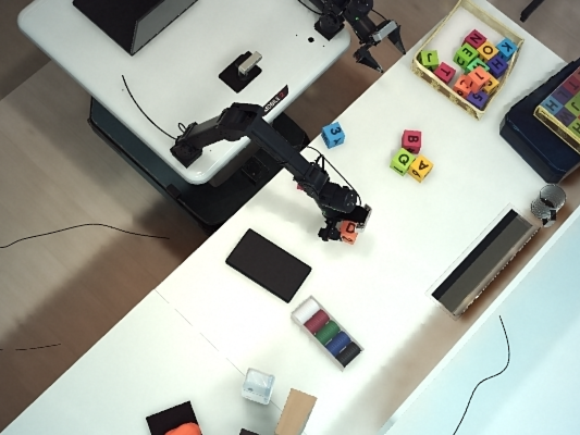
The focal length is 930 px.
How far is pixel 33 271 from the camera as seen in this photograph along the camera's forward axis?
3.304 m

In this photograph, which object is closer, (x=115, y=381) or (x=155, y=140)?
(x=115, y=381)

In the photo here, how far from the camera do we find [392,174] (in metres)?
2.702

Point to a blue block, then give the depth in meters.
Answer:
[508, 51], 2.825 meters

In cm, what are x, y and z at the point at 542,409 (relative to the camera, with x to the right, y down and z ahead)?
(66.7, 50.7, 246.7)

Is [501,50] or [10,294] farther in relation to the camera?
[10,294]

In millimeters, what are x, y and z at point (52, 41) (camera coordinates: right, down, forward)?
(-711, -527, 2801)

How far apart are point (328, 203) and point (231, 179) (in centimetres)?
99.1

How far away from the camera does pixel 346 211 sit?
2.392 metres

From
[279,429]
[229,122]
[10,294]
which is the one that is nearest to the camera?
[279,429]

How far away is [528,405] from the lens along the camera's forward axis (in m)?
2.469

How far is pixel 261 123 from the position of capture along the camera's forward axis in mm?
2296

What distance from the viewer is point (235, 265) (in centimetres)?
254.3

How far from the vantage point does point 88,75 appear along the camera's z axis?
108.96 inches

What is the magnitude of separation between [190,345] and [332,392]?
393mm

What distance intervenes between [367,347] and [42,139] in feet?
5.376

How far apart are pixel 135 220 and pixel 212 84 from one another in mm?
813

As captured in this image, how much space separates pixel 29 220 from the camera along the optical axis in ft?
11.077
